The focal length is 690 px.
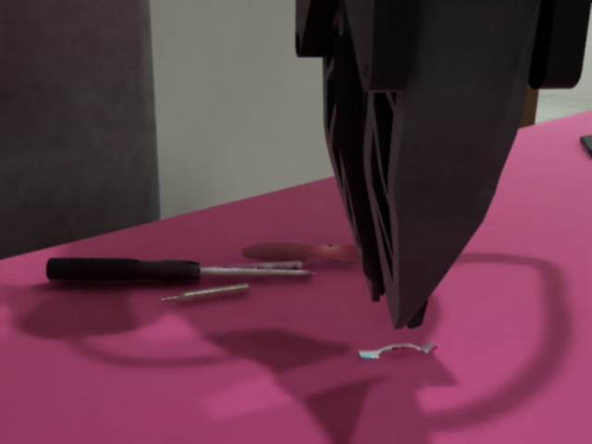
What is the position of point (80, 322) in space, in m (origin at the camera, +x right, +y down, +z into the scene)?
(-0.061, 0.028, 0.193)

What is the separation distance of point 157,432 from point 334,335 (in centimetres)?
5.9

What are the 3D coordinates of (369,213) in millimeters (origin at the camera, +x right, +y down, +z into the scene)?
(19, -2, 173)

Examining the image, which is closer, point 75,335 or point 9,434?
point 9,434

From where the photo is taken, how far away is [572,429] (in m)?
0.149

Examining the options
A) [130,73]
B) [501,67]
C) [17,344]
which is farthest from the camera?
[130,73]

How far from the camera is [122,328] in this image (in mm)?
190

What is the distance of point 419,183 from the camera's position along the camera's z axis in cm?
13.1

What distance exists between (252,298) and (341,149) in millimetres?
64

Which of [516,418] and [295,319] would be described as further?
[295,319]

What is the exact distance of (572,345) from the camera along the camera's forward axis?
184 mm

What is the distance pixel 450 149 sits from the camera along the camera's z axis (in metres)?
0.128

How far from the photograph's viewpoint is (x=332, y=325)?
0.193 metres

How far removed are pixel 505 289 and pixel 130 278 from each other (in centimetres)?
11.9

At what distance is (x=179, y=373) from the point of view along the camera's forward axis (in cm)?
16.8

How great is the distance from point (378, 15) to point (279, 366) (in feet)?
0.307

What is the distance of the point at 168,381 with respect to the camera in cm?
16.5
